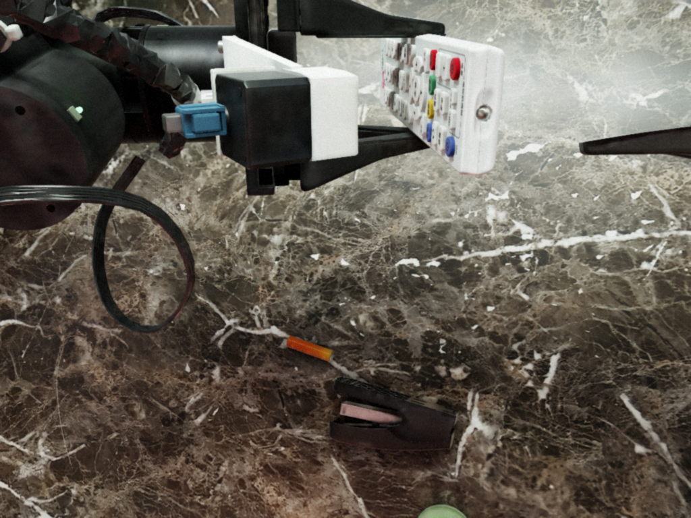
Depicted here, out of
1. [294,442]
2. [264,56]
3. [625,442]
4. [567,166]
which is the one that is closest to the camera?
[264,56]

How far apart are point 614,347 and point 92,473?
490 mm

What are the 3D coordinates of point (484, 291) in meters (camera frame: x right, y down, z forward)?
(0.115, 0.027, 0.487)

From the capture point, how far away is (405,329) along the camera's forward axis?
1.644 ft

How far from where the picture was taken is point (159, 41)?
0.899 feet

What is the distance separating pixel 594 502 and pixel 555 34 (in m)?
0.379

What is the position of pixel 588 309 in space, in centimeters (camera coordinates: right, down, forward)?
(19.2, 4.0, 46.3)

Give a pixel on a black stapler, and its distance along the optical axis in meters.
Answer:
(384, 430), 0.466 meters

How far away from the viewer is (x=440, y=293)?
19.55 inches

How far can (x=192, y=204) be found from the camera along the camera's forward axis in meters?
0.574

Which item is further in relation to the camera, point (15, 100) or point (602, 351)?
point (602, 351)

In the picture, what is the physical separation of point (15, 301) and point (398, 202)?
42.0 cm

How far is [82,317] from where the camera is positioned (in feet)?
1.948

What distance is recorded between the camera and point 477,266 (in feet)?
1.610

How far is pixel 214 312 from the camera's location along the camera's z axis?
553mm

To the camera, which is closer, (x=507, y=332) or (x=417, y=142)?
(x=417, y=142)

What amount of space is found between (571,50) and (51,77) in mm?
416

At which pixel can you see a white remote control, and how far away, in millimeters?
[454,79], 224 millimeters

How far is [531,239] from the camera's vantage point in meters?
0.481
